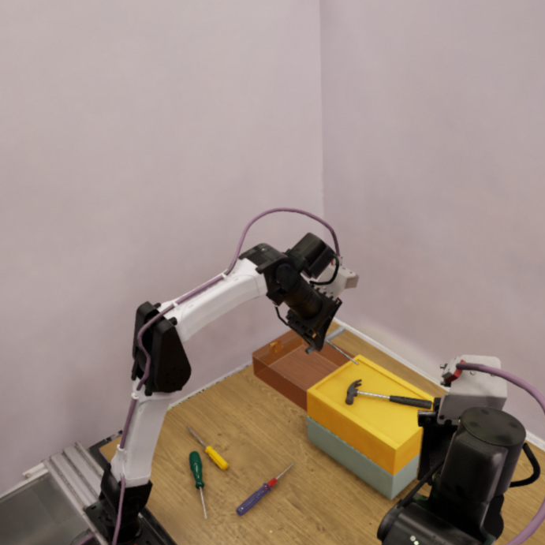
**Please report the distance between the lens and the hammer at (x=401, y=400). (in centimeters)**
119.9 centimetres

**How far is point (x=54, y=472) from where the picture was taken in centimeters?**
129.8 centimetres

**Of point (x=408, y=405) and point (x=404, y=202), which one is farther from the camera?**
Point (x=404, y=202)

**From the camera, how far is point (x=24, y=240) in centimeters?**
113.0 centimetres

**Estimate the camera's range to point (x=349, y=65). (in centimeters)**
135.9 centimetres

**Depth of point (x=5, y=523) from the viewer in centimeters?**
119.2 centimetres

